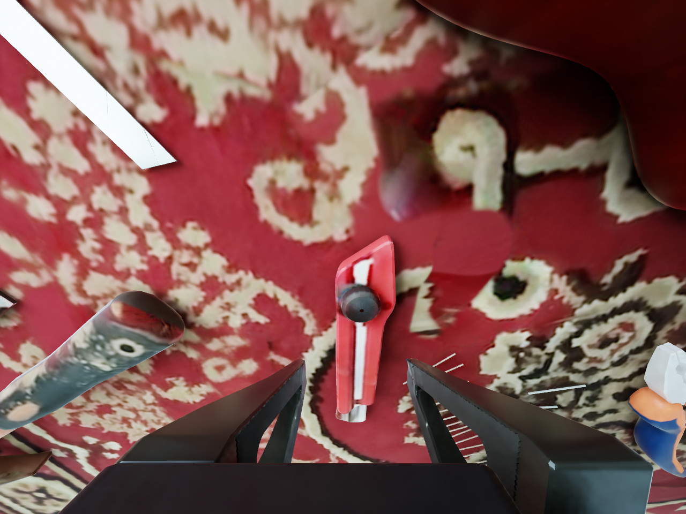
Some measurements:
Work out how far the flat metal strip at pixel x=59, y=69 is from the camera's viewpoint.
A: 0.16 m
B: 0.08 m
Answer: B
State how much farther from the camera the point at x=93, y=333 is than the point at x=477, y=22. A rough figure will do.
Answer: 0.04 m
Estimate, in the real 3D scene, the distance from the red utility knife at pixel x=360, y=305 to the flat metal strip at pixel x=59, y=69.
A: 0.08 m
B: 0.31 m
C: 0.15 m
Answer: C
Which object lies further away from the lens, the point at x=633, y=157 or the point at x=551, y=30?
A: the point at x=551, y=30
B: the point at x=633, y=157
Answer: B
